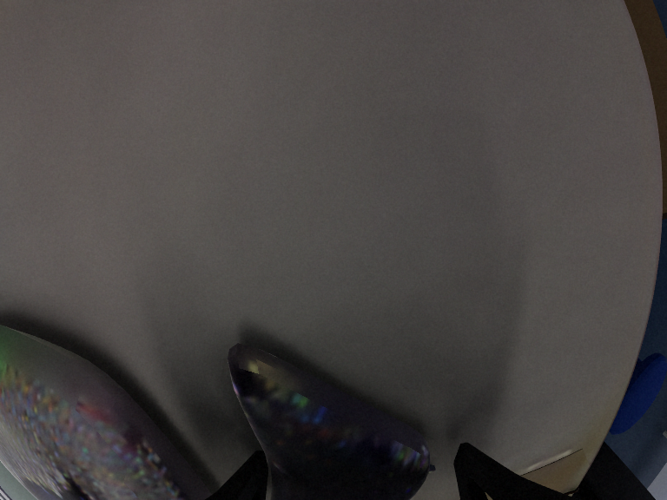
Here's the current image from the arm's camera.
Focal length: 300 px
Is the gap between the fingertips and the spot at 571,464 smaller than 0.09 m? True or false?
False
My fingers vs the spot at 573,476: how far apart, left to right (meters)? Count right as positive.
0.166
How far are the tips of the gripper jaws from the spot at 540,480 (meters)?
0.141
